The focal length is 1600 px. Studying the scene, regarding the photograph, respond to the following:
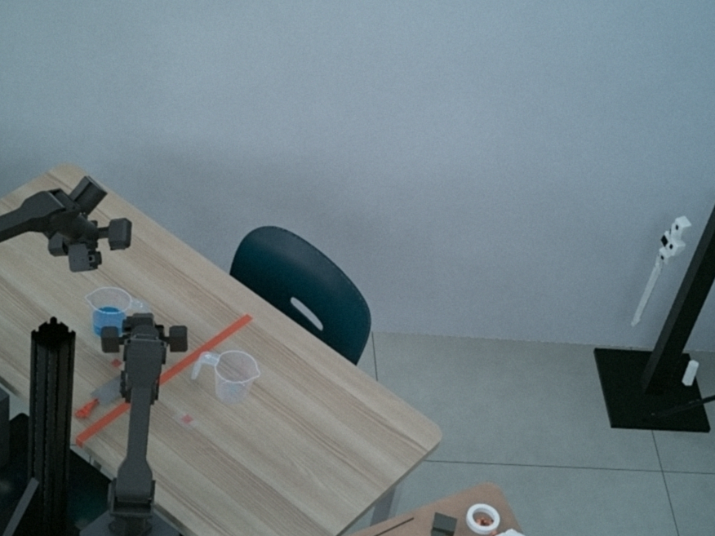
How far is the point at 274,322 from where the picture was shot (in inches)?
145.03

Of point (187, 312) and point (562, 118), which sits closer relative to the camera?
point (187, 312)

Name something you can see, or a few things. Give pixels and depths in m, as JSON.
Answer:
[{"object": "empty clear measuring cup", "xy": [241, 366], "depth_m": 3.510}, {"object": "silver metal plate", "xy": [106, 392], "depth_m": 3.454}]

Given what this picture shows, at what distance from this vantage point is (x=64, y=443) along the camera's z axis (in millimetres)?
3253

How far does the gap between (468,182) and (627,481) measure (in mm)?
959

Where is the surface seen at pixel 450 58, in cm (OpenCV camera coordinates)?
(23.4, -53.0, 404.9)

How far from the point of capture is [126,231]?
10.897ft

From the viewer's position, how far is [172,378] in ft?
11.535

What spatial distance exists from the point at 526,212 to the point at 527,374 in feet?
1.786

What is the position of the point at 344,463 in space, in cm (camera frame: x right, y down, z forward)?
(-2.7, 41.9, 342.1)

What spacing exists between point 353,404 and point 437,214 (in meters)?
1.018

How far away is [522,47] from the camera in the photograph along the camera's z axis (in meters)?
4.041

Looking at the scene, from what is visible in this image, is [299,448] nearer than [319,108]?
Yes

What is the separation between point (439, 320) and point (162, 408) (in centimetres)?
144.9

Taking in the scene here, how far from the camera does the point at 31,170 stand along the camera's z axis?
4215 mm

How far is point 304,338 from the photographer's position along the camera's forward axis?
12.020ft

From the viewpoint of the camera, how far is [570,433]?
4581 millimetres

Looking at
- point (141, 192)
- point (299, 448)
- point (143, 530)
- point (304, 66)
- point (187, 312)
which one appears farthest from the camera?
point (141, 192)
